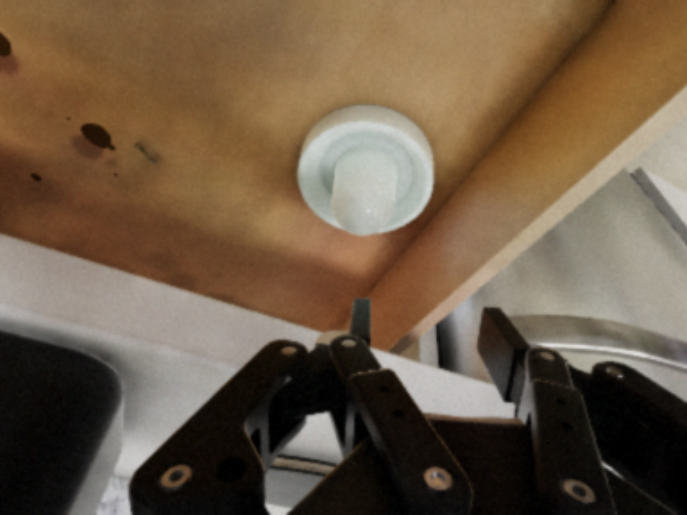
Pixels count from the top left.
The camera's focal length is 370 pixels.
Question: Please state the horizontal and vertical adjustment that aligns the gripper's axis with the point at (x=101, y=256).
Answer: In gripper coordinates, pointing the fingers straight at the point at (x=101, y=256) calls for a shift of 30.6 cm to the left and 3.8 cm down.

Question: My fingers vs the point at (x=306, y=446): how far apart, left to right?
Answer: Should be 7.0 cm to the left.

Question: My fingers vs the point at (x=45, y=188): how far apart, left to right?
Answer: Should be 30.9 cm to the left.

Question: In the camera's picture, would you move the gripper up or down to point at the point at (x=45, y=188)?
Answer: It has to go up to point at the point at (x=45, y=188).

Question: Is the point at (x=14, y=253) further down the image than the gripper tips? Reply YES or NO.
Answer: NO.

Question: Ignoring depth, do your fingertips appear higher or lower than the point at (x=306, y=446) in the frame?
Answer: The fingertips are higher in the frame.

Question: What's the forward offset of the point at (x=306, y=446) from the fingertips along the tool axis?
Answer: Something like 6.3 cm.

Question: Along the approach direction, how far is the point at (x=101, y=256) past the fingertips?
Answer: The point at (x=101, y=256): 21.6 cm.

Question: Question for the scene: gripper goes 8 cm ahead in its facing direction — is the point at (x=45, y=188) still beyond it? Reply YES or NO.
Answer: YES

